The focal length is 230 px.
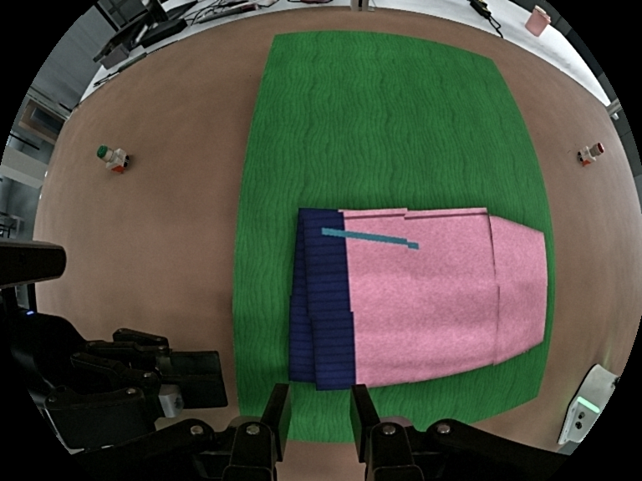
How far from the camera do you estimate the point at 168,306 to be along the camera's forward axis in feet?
0.881

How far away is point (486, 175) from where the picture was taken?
0.617ft

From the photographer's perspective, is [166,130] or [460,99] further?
[166,130]

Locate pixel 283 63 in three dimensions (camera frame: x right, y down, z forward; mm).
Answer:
(-47, -225, 224)

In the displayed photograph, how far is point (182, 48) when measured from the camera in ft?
1.186

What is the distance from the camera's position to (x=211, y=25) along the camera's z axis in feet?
1.232

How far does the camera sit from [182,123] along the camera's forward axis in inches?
12.34

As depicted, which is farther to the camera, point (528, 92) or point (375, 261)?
point (528, 92)

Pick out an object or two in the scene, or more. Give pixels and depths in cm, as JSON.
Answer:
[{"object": "jogging trousers", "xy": [396, 326], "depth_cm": 15.8}, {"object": "black angular block", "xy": [171, 32], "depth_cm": 37.5}, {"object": "green button switch", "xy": [119, 158], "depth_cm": 28.4}]

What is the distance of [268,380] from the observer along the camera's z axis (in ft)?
0.569

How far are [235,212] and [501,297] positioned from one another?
1.019ft

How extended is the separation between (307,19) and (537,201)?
0.566m

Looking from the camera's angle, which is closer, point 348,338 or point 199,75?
point 348,338

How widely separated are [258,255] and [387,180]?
131 mm

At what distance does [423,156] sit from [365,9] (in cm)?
49.5

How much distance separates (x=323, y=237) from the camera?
17.2 cm

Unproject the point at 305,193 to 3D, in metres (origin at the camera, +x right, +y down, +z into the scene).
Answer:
(-0.014, -0.041, 0.196)

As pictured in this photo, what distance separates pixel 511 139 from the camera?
0.631 feet
